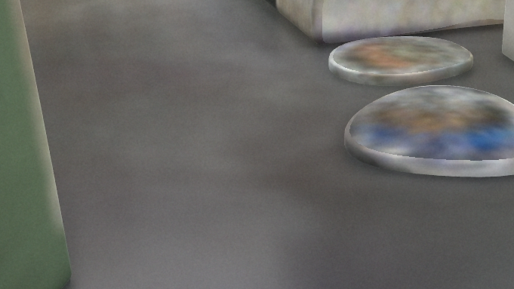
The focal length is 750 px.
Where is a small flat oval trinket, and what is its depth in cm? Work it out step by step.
Pixel: (394, 53)
Opposite edges: (328, 61), (473, 61)
Size in the image = 473 − 328 = 145 px
True size ≈ 5.4 cm
Depth = focal length × true size / size in the image = 750 × 5.4 / 145 = 27.9 cm
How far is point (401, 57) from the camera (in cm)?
28.3
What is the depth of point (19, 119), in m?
0.14
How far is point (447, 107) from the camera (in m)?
0.23
